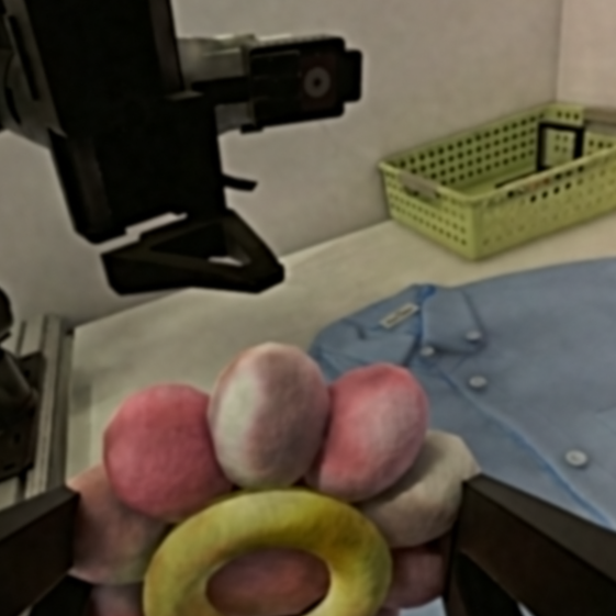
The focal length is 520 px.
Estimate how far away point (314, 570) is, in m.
0.078
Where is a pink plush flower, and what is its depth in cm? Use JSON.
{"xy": [227, 536], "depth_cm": 6.5}
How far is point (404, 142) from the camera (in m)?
0.713
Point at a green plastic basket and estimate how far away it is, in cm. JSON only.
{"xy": [474, 232], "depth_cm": 56.4}
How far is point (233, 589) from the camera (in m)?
0.078
